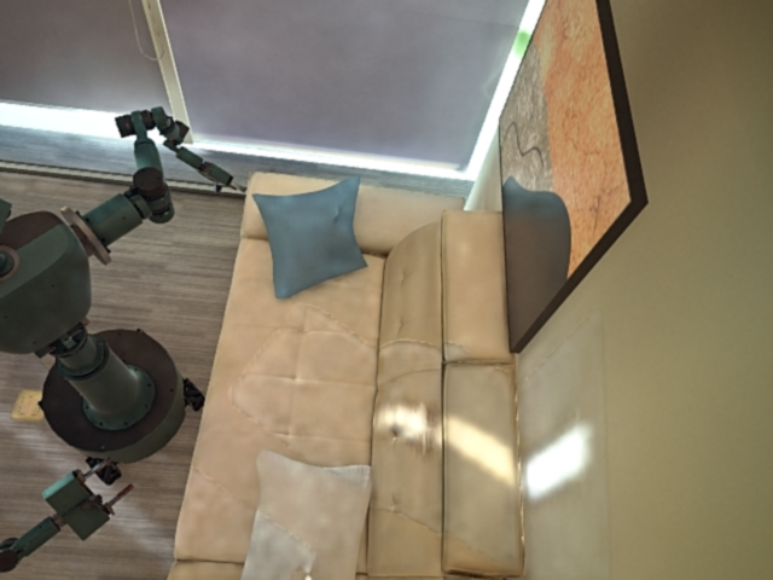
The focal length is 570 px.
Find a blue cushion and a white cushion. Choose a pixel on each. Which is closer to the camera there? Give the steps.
Blue cushion: at (307, 250), depth ≈ 220.3 cm
White cushion: at (325, 525), depth ≈ 175.8 cm
Depths: 175.8 < 220.3
Closer: white cushion
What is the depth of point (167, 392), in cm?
219.1
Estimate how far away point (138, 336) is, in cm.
228.1
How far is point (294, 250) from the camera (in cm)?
220.5
